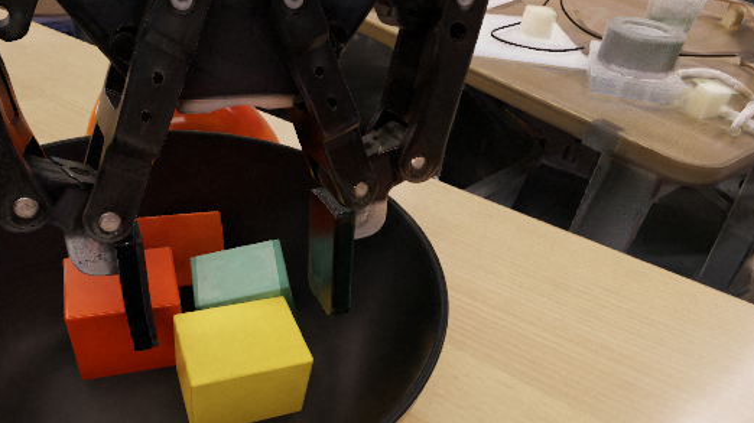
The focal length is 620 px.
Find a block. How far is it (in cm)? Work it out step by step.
Position in the image: (256, 276)
Opposite edges: (195, 302), (288, 282)
Apparent size = sqrt((288 - 195)**2 + (302 - 282)**2) = 95 px
Physical size ~ 3.3 cm
Depth = focal length * physical size / apparent size = 620 * 3.3 / 95 = 21.5 cm
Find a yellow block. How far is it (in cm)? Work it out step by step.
Position in the image: (224, 354)
Opposite edges: (179, 377), (307, 346)
Apparent size = sqrt((307 - 179)**2 + (377 - 346)**2) = 132 px
Physical size ~ 4.5 cm
Depth = focal length * physical size / apparent size = 620 * 4.5 / 132 = 21.1 cm
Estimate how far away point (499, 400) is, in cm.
23.9
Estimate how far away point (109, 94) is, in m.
0.162
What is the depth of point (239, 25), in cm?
14.9
